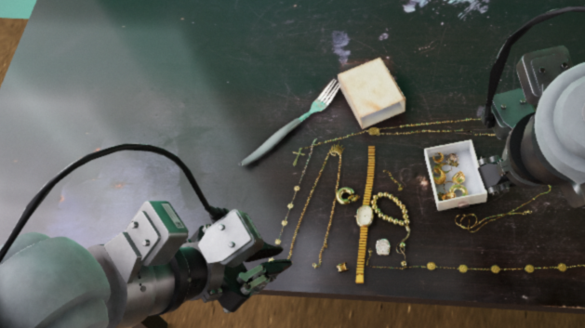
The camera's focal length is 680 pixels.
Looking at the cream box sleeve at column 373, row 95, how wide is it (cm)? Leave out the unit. 7.5
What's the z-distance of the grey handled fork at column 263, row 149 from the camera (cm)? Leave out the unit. 97.8
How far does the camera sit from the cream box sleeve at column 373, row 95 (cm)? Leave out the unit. 97.1
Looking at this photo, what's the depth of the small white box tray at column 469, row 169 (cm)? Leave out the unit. 92.1
